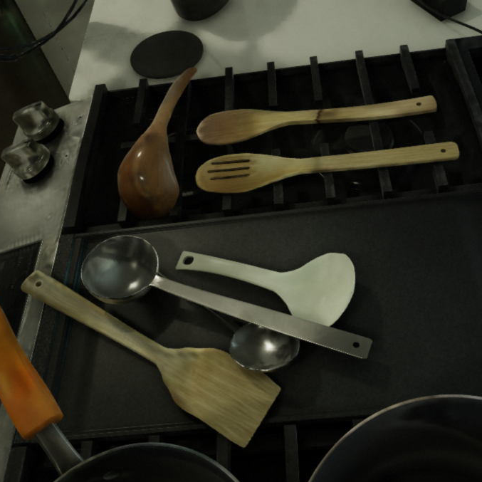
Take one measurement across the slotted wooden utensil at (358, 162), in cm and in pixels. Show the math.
Real size ~ 29.8 cm
Edges: (195, 176), (459, 154)
Size in pixels = sqrt((459 - 195)**2 + (176 - 154)**2) = 265 px
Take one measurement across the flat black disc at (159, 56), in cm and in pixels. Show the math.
Real size ~ 11.2 cm
Edges: (131, 66), (202, 42)
Size in pixels = sqrt((202 - 131)**2 + (66 - 42)**2) = 75 px
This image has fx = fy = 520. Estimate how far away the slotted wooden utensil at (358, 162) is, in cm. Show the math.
Distance from the camera = focal length * real size / size in pixels = 520 * 29.8 / 265 = 58.5 cm
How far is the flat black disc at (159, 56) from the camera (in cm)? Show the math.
Distance from the camera = focal length * real size / size in pixels = 520 * 11.2 / 75 = 77.7 cm
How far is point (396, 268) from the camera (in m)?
0.515
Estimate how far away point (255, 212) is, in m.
0.593
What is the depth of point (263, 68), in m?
0.749
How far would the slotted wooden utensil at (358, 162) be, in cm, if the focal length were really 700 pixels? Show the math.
Distance from the camera = focal length * real size / size in pixels = 700 * 29.8 / 265 = 78.7 cm
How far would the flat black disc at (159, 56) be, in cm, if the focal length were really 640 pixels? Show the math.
Distance from the camera = focal length * real size / size in pixels = 640 * 11.2 / 75 = 95.6 cm
